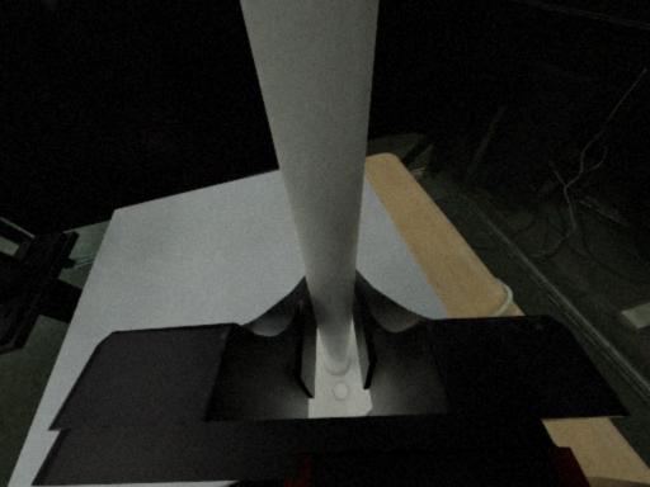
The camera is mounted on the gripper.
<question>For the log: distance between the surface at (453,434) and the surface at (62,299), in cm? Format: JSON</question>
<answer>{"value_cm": 60.1}</answer>
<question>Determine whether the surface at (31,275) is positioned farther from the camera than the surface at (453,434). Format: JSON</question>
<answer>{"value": true}</answer>
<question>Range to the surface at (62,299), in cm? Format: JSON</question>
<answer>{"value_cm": 39.8}</answer>
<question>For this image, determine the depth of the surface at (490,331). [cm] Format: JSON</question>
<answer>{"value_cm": 3.2}</answer>
